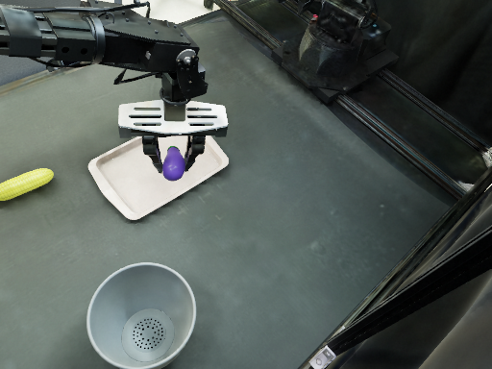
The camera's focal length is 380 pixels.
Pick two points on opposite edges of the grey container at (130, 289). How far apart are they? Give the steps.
Actual span ≈ 12.4 cm
Edges: (86, 315), (195, 315)
Span in pixels = 195 - 86 = 109 px
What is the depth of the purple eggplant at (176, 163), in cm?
58.7
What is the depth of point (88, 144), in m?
0.71
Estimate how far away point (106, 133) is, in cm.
72.7
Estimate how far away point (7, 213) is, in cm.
60.9
